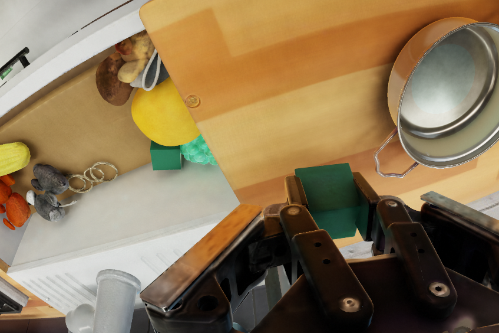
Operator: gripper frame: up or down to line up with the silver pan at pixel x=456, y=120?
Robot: Up
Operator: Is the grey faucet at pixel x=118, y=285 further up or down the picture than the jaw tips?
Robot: Down
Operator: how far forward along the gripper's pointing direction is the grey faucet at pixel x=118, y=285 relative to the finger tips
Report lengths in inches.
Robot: 2.4 in
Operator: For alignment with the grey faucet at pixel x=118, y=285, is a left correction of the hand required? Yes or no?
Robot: Yes
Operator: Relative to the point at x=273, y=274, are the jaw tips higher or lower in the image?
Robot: Higher
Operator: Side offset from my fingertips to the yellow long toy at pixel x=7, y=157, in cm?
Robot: Left: 29.5 cm
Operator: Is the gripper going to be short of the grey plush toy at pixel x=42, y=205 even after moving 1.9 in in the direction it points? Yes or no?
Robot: Yes
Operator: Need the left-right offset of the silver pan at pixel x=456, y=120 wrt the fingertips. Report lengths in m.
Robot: Right: 0.108 m
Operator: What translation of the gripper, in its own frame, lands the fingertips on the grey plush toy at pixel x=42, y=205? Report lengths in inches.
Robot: Left: 11.2 in, then down: 2.8 in, then forward: 4.4 in
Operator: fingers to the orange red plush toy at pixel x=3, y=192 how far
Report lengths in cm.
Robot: 35.2 cm
